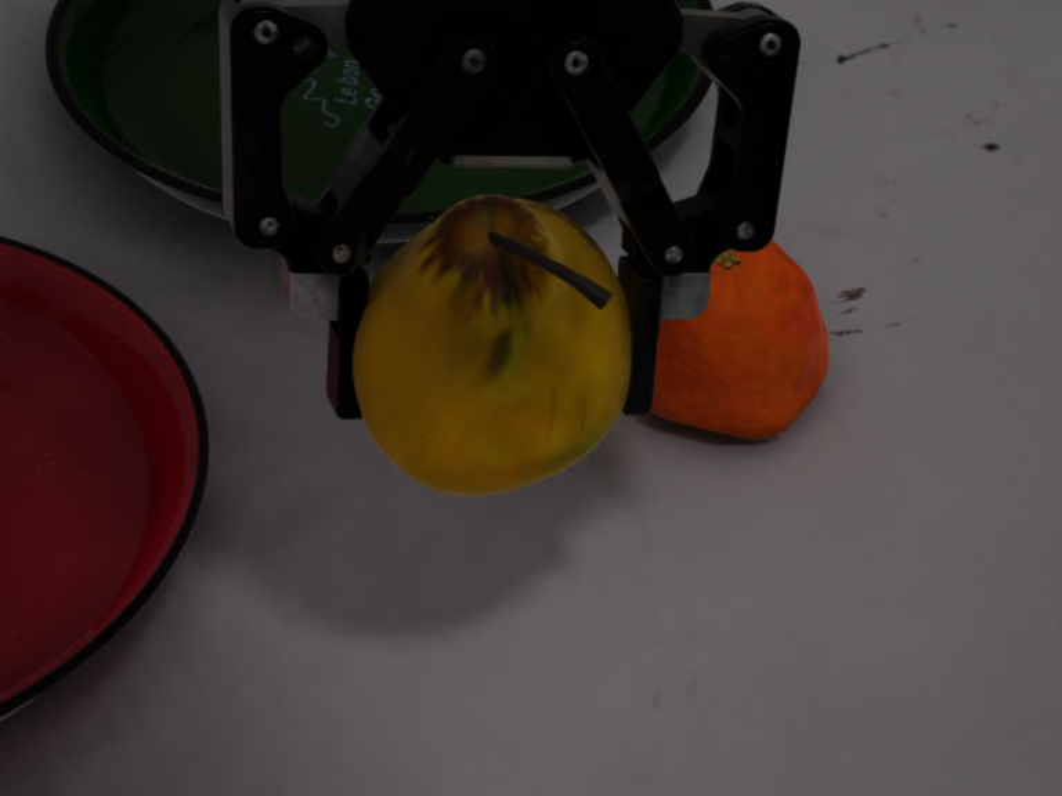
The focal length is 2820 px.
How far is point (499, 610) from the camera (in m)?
0.766
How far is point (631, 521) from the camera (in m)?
0.796
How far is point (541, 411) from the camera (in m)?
0.690
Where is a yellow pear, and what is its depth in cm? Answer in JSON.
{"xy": [492, 350], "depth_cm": 67.1}
